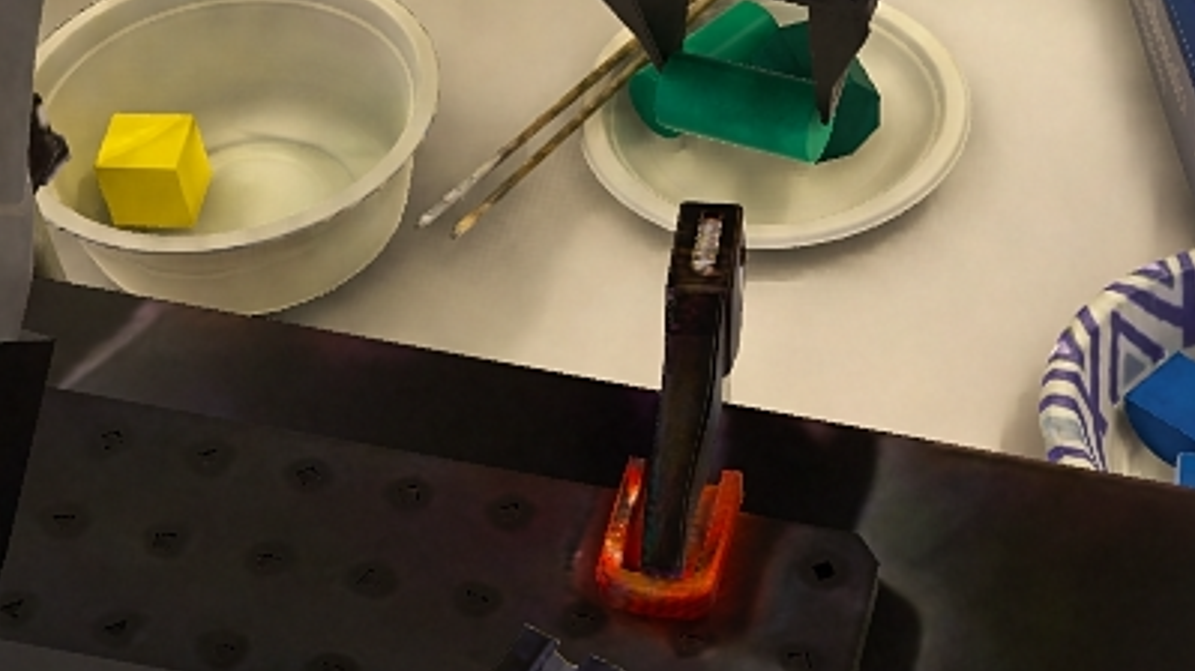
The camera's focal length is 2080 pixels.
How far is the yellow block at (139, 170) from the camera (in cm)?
80.0
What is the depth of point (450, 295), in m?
0.76
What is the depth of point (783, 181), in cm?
79.3
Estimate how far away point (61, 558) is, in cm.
48.2
